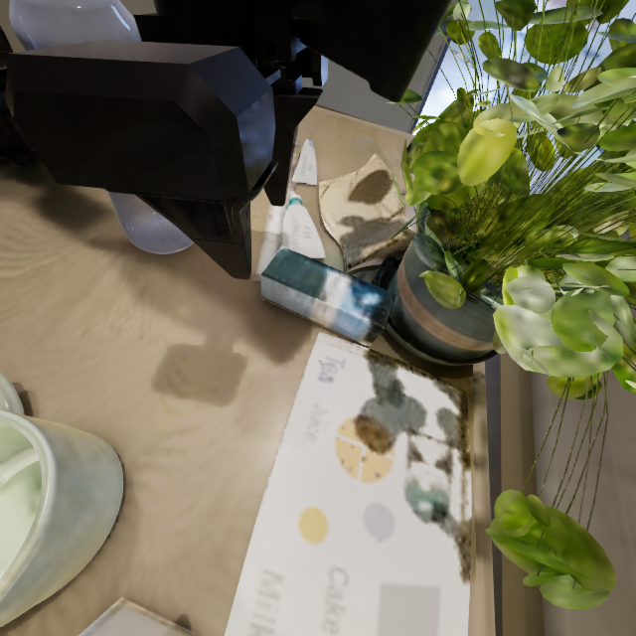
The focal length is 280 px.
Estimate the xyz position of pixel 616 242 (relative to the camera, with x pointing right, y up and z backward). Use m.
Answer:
(0.175, 0.044, -0.162)

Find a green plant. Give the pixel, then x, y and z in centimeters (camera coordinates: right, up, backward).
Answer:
(458, 289), at (9.1, 1.8, -17.9)

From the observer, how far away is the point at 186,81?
0.199 feet

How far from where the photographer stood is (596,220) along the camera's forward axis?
20.9cm

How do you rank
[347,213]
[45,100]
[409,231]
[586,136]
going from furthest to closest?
[347,213]
[409,231]
[586,136]
[45,100]

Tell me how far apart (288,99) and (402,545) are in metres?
0.316

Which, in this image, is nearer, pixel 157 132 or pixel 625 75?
pixel 157 132

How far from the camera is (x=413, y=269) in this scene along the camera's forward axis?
0.238 m

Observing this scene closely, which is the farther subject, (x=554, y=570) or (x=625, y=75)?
(x=554, y=570)

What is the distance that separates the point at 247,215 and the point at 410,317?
186 mm

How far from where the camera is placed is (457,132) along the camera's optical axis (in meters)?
0.183

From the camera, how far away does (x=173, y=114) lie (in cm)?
6.3

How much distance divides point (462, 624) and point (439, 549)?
1.60 inches

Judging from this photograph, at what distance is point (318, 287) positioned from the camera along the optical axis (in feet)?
0.846

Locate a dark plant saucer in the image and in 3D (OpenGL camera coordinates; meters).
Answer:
(401, 338), at (0.082, -0.020, -0.270)

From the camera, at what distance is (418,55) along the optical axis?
0.331ft

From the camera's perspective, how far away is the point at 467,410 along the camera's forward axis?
10.29 inches

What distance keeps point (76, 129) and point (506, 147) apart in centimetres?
16.5

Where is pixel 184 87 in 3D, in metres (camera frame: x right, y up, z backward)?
(-0.029, 0.050, -0.061)

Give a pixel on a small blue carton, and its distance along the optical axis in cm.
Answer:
(357, 304), 25.4 cm
